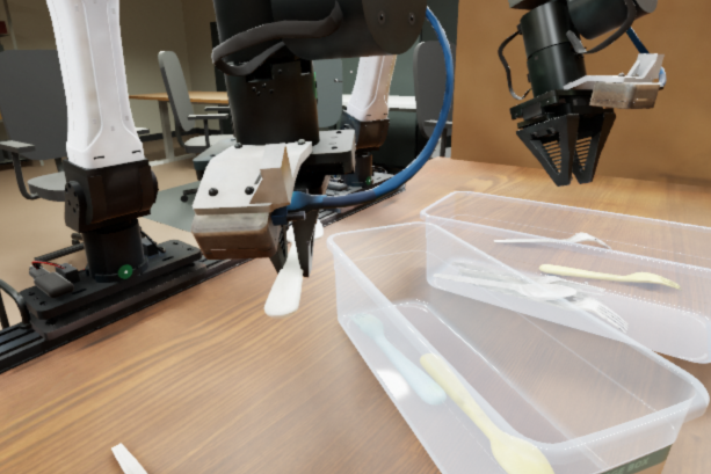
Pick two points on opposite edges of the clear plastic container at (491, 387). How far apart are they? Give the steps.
Real span ≈ 16.3 cm
Edges: (434, 462), (540, 285)
Apparent span = √((540 − 434)² + (462 − 285)²) = 206 px
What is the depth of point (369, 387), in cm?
40.7
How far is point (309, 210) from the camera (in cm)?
23.7
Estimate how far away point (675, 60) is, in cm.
94.7
